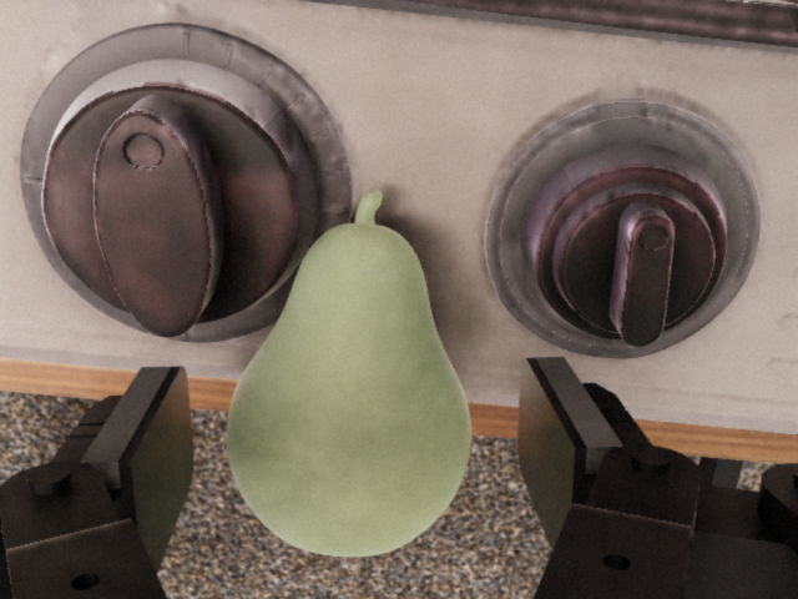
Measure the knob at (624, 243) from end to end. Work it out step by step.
Real size ≈ 3.5 cm
Opposite edges: (581, 330), (671, 149)
Size in the image = sqrt((671 - 581)^2 + (330 - 149)^2) = 202 px
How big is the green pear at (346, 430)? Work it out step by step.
Real size ≈ 4.7 cm
Opposite edges: (295, 278), (388, 551)
Size in the image = sqrt((388 - 295)^2 + (551 - 278)^2) = 288 px
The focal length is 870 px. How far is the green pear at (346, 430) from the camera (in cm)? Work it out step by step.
Distance from the camera = focal length * real size / size in the image = 870 * 4.7 / 288 = 14.2 cm
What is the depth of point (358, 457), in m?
0.132
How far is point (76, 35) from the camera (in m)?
0.148
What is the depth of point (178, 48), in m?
0.146
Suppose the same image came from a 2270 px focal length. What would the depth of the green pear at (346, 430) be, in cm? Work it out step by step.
Distance from the camera = focal length * real size / size in the image = 2270 * 4.7 / 288 = 37.0 cm
